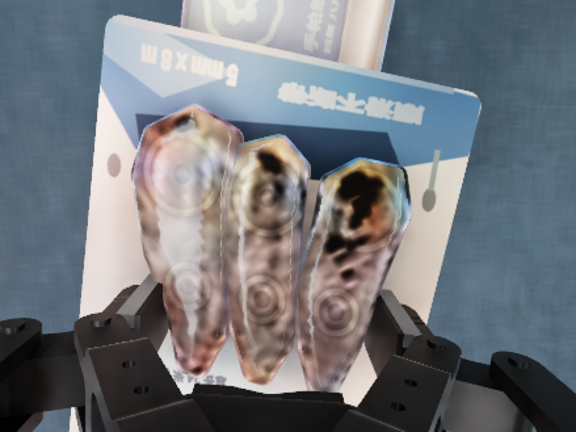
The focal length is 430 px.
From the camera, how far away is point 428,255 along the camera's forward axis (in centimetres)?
15.3

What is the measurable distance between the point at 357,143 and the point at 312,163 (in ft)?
0.053

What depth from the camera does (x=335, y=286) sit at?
14.0cm

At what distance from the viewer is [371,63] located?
162mm

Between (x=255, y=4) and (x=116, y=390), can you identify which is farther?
(x=255, y=4)

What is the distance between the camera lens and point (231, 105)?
0.461ft

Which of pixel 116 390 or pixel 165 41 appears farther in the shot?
pixel 165 41

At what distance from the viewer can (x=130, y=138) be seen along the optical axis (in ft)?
0.466

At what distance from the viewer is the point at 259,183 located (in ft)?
0.433

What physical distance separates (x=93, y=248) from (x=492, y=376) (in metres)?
0.128

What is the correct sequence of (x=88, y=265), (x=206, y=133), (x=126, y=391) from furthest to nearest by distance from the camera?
1. (x=88, y=265)
2. (x=206, y=133)
3. (x=126, y=391)

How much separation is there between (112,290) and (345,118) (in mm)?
101

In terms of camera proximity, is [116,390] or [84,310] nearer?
[116,390]

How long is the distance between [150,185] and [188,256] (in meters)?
0.025

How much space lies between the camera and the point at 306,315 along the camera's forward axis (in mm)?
142

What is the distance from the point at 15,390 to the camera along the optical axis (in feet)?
0.323

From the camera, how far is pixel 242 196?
5.23 inches

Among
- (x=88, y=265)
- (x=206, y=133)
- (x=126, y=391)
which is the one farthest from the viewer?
(x=88, y=265)

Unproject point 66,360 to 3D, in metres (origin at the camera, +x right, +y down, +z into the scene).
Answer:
(-0.052, 0.034, 0.101)

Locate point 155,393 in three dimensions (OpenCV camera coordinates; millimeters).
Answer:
(-23, 31, 74)

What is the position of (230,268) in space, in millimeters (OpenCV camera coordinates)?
(-19, 17, 138)

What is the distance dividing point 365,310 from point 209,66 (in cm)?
9.4

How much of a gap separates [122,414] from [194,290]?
7.1 cm
